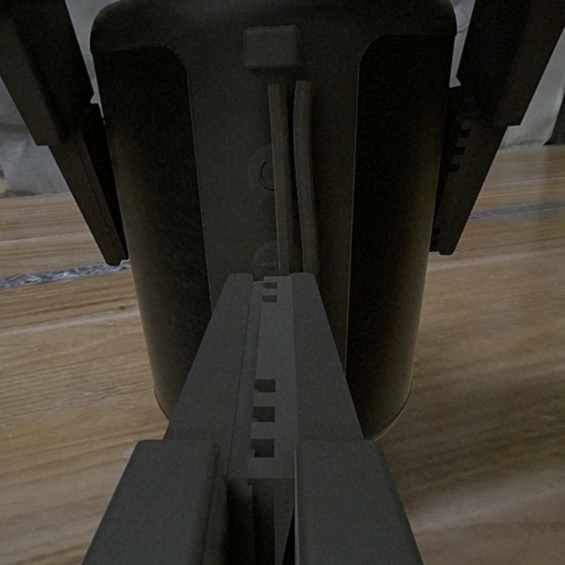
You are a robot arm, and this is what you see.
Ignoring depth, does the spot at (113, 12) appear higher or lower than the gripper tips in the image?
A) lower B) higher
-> B
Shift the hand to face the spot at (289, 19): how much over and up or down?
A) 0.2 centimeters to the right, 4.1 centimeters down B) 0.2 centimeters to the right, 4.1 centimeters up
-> B
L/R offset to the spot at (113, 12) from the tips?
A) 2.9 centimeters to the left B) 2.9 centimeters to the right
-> A
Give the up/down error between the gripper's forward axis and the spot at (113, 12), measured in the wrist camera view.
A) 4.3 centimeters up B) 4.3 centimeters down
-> A
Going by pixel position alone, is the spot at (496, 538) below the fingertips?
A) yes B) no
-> A
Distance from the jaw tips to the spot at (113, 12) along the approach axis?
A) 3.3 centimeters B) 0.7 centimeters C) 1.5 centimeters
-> A
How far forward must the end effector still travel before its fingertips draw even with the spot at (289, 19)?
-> 1.9 centimeters.
